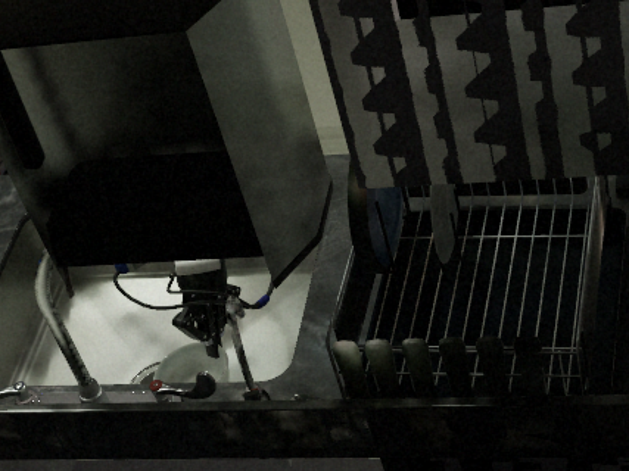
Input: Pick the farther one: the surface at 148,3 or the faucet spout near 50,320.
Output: The faucet spout near 50,320
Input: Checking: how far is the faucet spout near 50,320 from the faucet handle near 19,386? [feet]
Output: Around 0.6 feet
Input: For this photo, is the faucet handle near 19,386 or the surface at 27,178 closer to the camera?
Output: The surface at 27,178
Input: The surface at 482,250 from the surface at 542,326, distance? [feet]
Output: Around 0.6 feet
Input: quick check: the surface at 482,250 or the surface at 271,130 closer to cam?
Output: The surface at 271,130
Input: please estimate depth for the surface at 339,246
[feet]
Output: Around 7.1 feet
